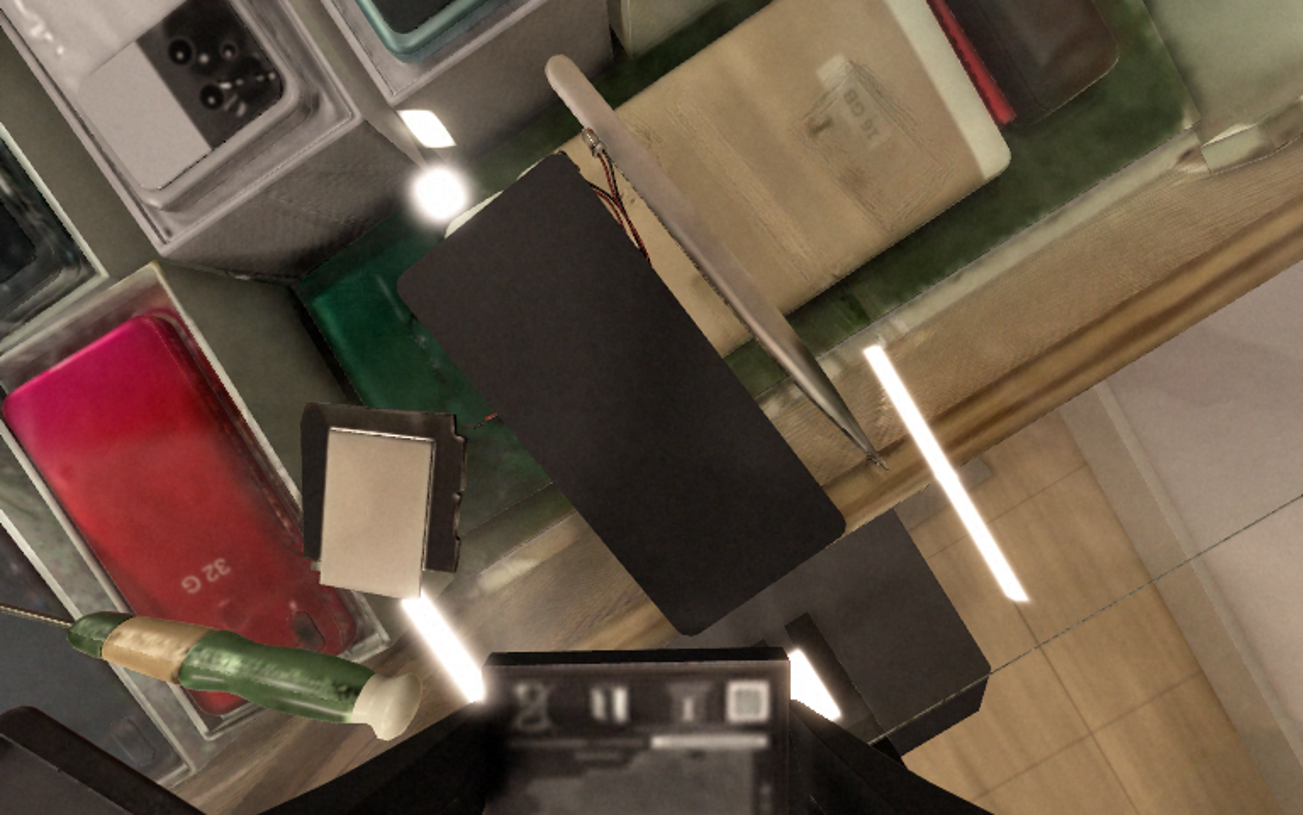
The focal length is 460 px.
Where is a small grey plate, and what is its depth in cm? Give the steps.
Position in the image: (360, 489)
Endpoints: (371, 592), (387, 409)
Size in the image = √((387 − 371)² + (592 − 409)²) = 184 px
Actual size ≈ 5.0 cm
Depth = focal length × actual size ÷ size in the image = 460 × 5.0 ÷ 184 = 12.5 cm
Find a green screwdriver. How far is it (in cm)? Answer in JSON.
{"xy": [112, 635], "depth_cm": 11.9}
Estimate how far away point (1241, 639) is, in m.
0.987
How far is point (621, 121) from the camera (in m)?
0.117
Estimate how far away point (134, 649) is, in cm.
11.8
